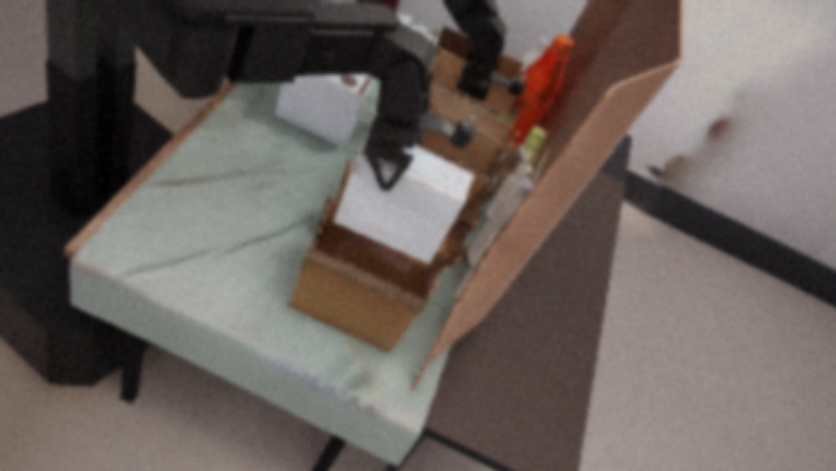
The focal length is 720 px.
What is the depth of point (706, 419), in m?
2.20
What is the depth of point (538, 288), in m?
1.52
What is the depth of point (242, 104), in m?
1.57
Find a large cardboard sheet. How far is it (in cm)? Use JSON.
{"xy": [651, 33], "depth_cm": 117.0}
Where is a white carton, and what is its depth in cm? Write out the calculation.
Pixel: (430, 207)
Edges: (351, 173), (454, 219)
Size in pixels = sqrt((454 - 351)^2 + (219 - 173)^2) = 113 px
Actual size: about 16.5 cm
Depth = focal length * actual size / size in pixels = 720 * 16.5 / 113 = 105.1 cm
